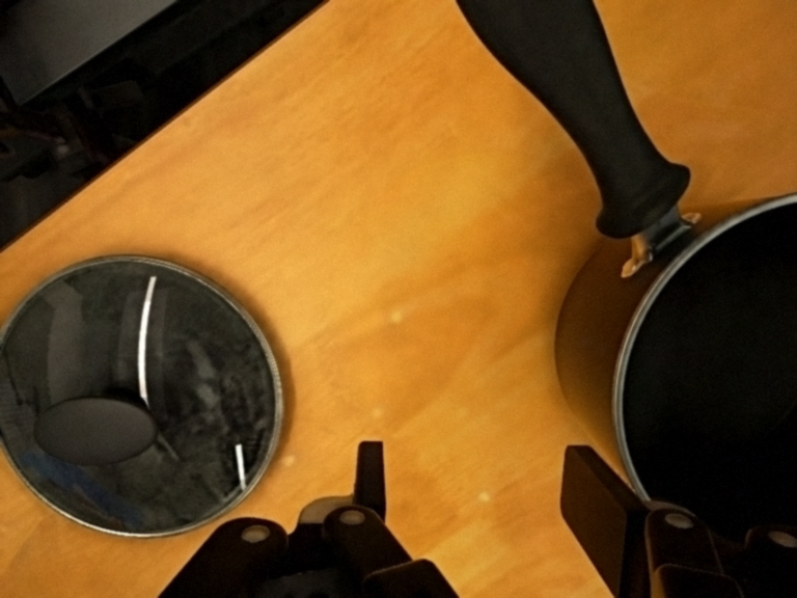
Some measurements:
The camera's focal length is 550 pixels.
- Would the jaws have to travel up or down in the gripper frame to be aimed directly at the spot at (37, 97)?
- Up.
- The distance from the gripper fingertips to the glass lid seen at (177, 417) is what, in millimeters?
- 199mm.
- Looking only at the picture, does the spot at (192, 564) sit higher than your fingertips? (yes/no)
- No.
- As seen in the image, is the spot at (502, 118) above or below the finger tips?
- Above.
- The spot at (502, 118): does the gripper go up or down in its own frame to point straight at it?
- Up.
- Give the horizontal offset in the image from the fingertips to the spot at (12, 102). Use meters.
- Left 0.213m.
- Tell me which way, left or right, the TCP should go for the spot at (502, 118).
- Right.
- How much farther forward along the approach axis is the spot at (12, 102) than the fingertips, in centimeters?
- 16.0cm.
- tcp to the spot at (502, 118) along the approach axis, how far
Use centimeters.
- 16.8cm.
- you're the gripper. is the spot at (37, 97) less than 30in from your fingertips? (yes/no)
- Yes.
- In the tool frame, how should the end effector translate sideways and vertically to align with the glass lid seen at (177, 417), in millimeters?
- Left 135mm and down 40mm.
